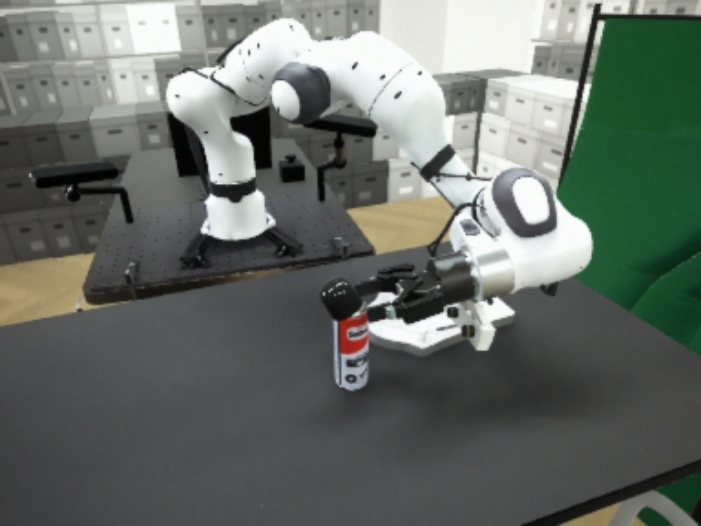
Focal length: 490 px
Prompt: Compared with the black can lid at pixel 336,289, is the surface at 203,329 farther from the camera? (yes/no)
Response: Yes.

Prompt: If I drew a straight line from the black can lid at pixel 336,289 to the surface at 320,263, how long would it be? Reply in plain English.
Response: It's about 479 mm.

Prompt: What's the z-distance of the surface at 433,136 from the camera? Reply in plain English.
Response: I'd estimate 807 mm.

